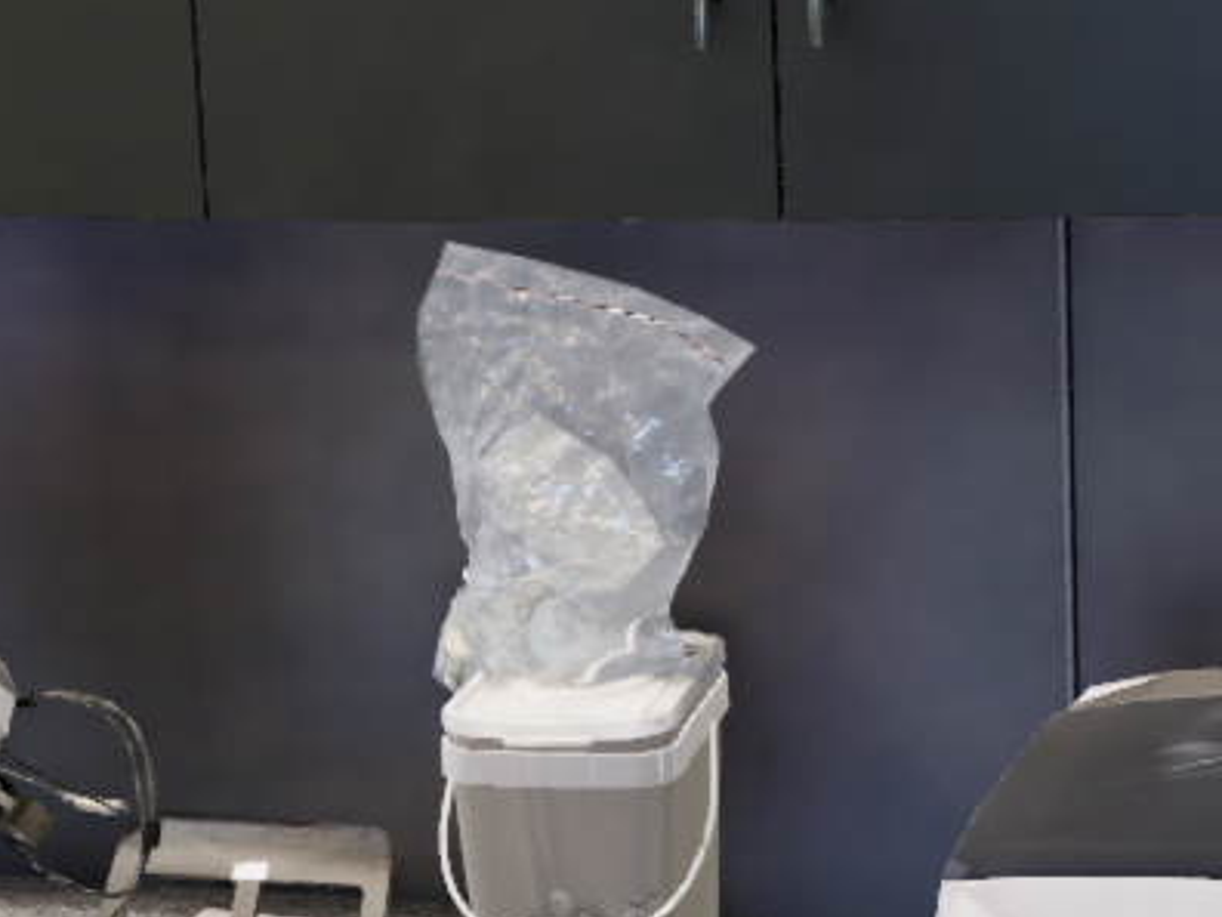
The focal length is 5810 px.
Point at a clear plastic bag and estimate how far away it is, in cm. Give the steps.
Location: (529, 344)
Edge pixels: (533, 678), (595, 274)
Size in pixels = √((595 − 533)² + (678 − 274)²) = 409 px
Real size ≈ 31.9 cm
Distance from the camera = focal length × real size / size in pixels = 5810 × 31.9 / 409 = 453.2 cm
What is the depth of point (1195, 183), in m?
4.10
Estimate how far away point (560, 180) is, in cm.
424.5
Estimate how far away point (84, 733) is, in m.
4.88
